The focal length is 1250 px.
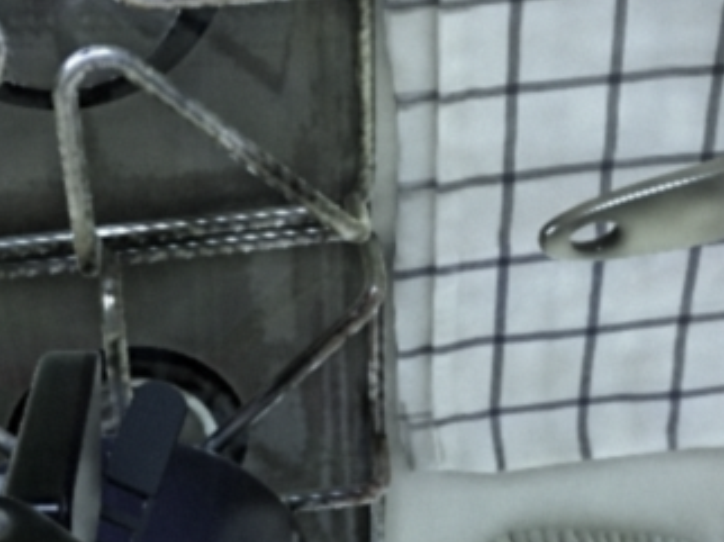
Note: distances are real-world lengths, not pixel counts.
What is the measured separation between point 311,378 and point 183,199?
0.352 ft

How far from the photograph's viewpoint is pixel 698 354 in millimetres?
549

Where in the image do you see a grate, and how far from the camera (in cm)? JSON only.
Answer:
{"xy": [86, 246], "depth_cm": 42.7}

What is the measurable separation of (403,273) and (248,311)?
6.9 centimetres

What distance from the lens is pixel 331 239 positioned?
485mm

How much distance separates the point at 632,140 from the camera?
1.591ft

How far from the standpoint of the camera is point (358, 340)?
1.713 ft

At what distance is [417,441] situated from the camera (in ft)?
1.805

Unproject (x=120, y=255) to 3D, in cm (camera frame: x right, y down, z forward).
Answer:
(-9.2, -0.6, 47.0)

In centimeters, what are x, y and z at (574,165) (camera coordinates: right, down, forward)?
(8.0, -4.1, 48.6)

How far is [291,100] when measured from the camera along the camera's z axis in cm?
47.1

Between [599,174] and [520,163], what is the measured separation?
3.3 cm

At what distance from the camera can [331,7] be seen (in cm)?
44.2

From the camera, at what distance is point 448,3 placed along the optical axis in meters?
0.435

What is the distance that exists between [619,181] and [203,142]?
161mm
